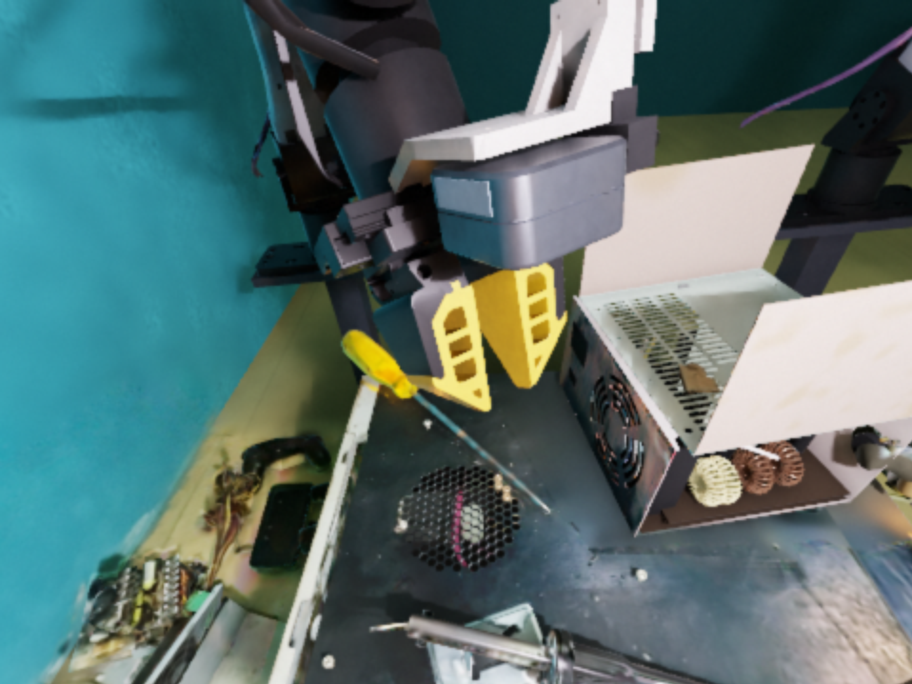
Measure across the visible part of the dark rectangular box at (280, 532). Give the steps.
True size ≈ 16.0 cm
Edges: (273, 571), (291, 484)
Apparent size = √((291 − 273)² + (571 − 484)²) = 89 px
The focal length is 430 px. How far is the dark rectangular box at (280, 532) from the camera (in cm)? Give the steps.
Depth = focal length × true size ÷ apparent size = 430 × 16.0 ÷ 89 = 77.3 cm
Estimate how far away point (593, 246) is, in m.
0.290
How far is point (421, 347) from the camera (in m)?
0.170
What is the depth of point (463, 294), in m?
0.168
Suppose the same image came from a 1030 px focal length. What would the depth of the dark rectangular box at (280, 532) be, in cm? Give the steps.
Depth = focal length × true size ÷ apparent size = 1030 × 16.0 ÷ 89 = 185.2 cm
